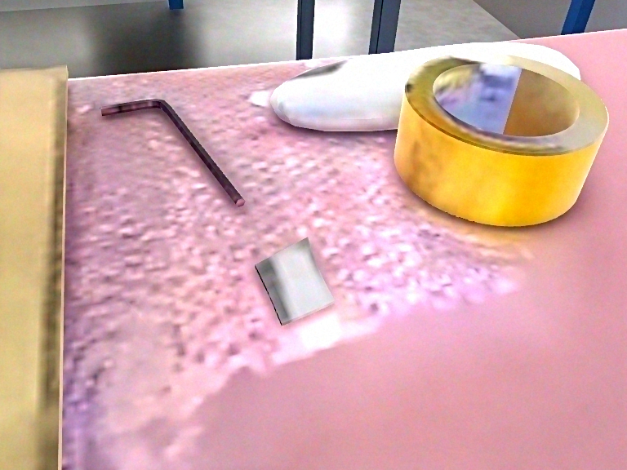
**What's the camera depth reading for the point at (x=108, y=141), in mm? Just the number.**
353

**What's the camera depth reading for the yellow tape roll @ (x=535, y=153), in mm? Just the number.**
286

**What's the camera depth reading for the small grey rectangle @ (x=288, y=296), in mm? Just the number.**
269

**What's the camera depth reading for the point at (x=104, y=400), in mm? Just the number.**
228

